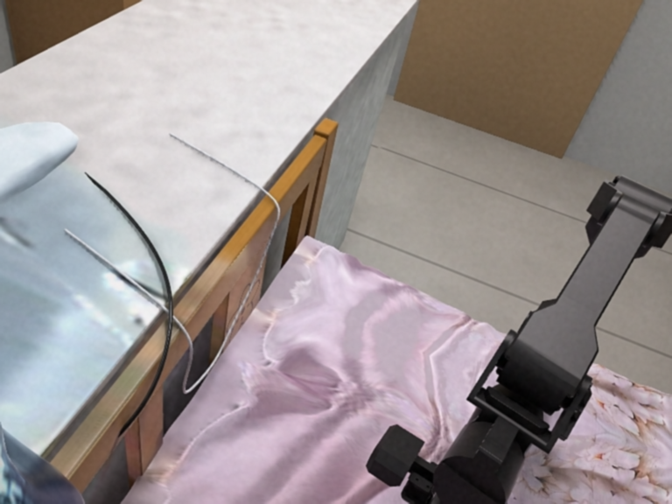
Relative to the camera, the surface at (278, 285) sits at a depth of 958mm.
The picture puts the surface at (333, 386) at a depth of 844mm.
Between the surface at (346, 289) and the surface at (387, 423), the one that lies farther from the camera is the surface at (346, 289).
The distance from the camera to the surface at (393, 229) is 2148mm.
From the viewpoint of this photo, the surface at (290, 408) is 815mm away.
Relative to the camera, the surface at (408, 381) sits at a depth of 890mm.
